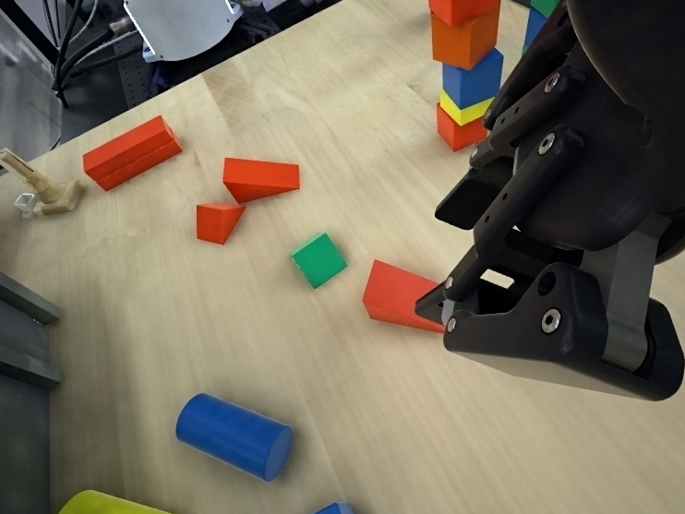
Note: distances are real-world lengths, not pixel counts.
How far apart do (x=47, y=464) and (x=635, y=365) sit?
1.068ft

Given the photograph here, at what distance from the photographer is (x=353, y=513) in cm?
19.4

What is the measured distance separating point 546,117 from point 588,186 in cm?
4.1

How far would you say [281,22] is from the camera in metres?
0.713

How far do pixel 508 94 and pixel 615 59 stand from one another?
0.101m

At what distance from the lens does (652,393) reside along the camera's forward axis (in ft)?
0.256

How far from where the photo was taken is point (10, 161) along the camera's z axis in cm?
34.8

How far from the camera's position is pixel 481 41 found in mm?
236

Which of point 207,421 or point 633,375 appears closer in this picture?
point 633,375

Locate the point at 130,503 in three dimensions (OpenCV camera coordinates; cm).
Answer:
(-11.7, 13.6, 20.9)

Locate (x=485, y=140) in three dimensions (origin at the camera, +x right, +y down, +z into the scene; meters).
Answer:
(0.060, -0.049, 0.163)

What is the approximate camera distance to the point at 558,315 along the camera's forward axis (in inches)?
3.12

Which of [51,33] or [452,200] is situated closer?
[452,200]

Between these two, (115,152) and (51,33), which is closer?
(115,152)

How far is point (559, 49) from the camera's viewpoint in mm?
140

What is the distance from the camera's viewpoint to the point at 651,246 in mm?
84

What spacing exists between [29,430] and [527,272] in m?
0.312

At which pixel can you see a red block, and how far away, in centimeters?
[110,154], 37.3 centimeters
